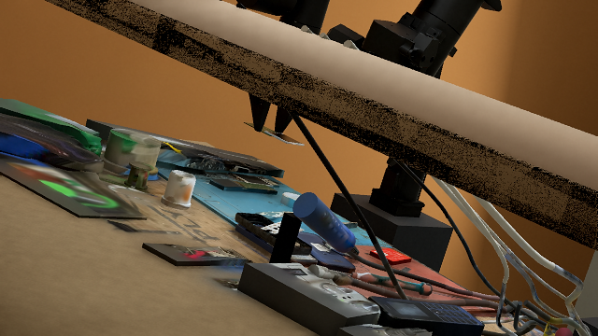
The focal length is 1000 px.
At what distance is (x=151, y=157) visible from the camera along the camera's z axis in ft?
4.30

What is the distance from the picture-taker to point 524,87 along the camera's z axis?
2.72 metres

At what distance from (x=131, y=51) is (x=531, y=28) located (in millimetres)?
1237

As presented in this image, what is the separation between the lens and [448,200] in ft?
8.73

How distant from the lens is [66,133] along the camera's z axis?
129.8cm

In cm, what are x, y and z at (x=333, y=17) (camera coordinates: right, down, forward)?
(7.4, -32.5, 214.9)

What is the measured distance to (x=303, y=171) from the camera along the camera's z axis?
2250 millimetres

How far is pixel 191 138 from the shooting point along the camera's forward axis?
6.569ft

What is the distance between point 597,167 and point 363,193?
2.03 meters

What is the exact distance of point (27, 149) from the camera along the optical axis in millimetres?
1219

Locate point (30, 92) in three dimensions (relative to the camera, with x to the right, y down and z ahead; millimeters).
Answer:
(-466, -130, 1730)

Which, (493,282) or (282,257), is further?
(493,282)

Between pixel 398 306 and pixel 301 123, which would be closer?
pixel 301 123

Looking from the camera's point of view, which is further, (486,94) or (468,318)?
(486,94)

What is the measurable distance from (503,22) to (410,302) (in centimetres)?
167.1

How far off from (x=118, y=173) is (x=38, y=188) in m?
0.18

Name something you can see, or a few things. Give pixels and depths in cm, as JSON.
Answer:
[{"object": "green spool", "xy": [141, 179], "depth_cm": 125.0}, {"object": "blue tool handle", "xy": [336, 229], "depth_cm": 107.5}]

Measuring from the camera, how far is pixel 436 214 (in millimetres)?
2646
